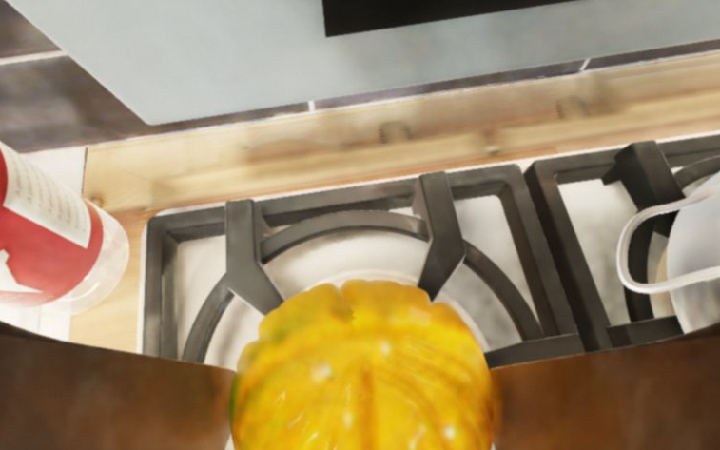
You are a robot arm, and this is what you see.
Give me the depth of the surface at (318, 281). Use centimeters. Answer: 14.4
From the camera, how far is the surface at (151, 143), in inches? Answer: 7.1
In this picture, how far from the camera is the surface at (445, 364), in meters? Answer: 0.082
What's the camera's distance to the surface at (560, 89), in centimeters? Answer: 19.0
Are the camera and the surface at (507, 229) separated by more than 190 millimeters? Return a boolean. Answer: false
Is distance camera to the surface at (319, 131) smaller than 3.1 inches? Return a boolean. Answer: false
